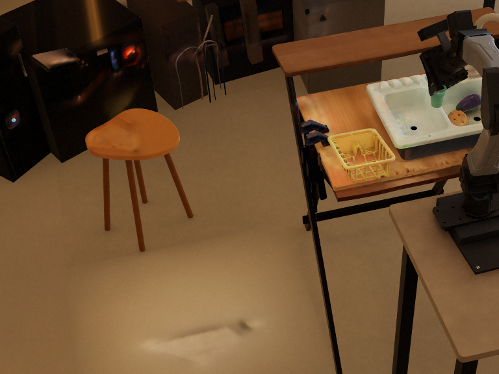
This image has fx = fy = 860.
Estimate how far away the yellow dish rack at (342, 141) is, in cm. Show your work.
True size ≈ 13.4 cm
Opposite edges: (339, 159), (391, 150)
Size in the image = sqrt((391 - 339)^2 + (159 - 150)^2) = 53 px
Depth = focal length * true size / size in the image = 860 * 13.4 / 53 = 217.4 cm
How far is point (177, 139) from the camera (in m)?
2.820
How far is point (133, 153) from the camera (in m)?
2.783
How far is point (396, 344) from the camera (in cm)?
244.6
